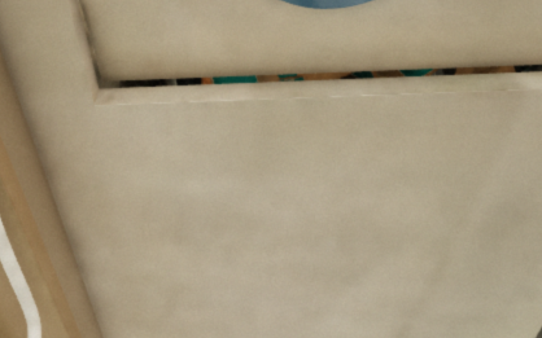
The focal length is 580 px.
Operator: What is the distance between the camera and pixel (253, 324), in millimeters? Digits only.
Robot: 529
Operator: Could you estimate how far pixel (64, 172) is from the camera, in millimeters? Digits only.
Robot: 384
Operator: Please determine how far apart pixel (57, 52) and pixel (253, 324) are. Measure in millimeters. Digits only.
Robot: 314
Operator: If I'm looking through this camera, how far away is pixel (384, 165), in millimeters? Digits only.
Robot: 395
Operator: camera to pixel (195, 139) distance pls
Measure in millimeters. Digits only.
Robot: 369
